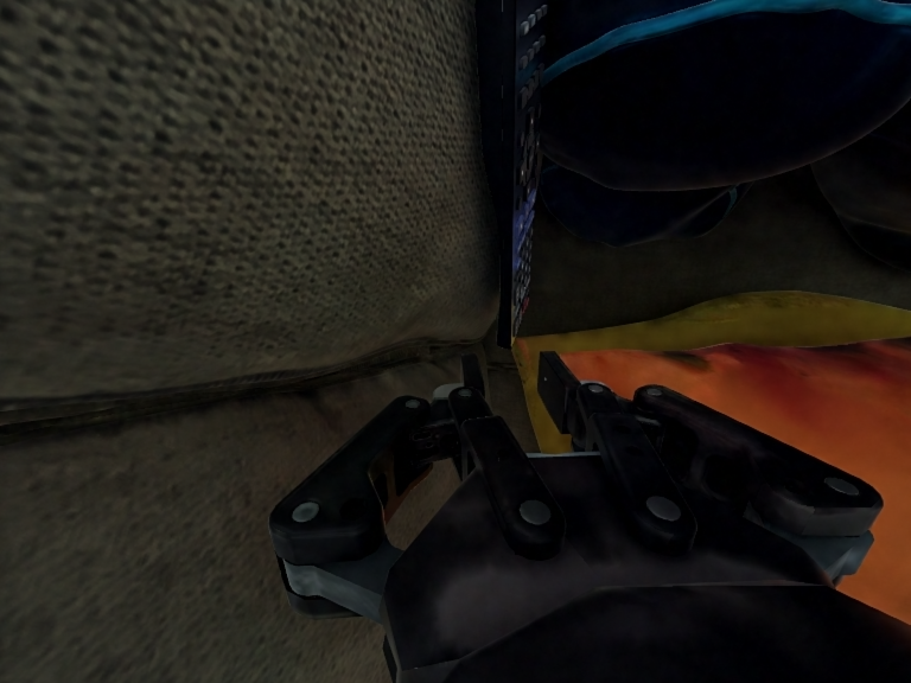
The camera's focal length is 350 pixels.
* **gripper advance to level with pixel x=637, y=281 (centimeters):** 18.6
* **pixel x=397, y=359 L/R of the gripper:** left
* **end-effector offset to pixel x=496, y=146 (centimeters; count left and down and forward as positive):** [0.8, -9.6, 0.6]
* **TCP advance needed to reach pixel x=397, y=359 (centimeters):** 6.6
* **wrist-cam TCP alignment to pixel x=637, y=281 (centimeters; use signs: + is left and down):** [-16.1, -0.6]
